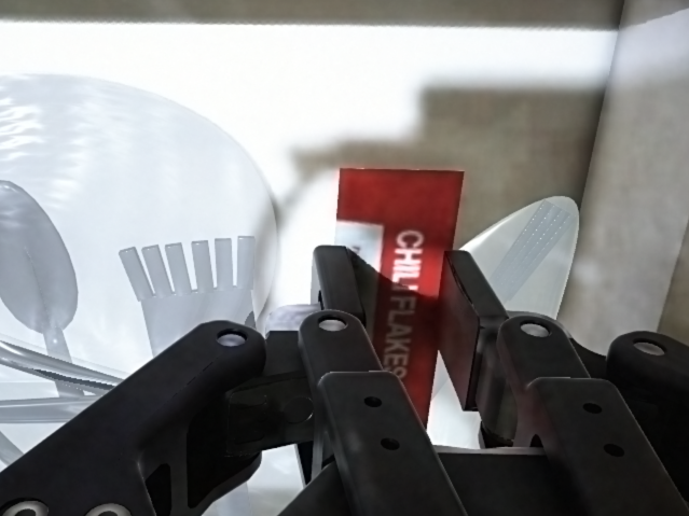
- Is the separation between the point at (302, 1) and the camera under 30 centimetres? Reply YES or NO.
- YES
- Distance of the point at (564, 354) from the lens? No need to be exact. Write numbers in words.
- twelve centimetres
- How far is the point at (396, 176) from where the picture was taken? No need to be exact. Write numbers in words.
- sixteen centimetres
- Estimate the camera's range to the point at (395, 296). No need to be exact. Write numbers in words.
- seventeen centimetres
- Okay, the point at (644, 134) versus the point at (246, 403): which one's closer to the camera?
- the point at (246, 403)
- How far into the scene is the point at (82, 429), counting from the camera? No need to be exact. Write numbers in words.
- nine centimetres
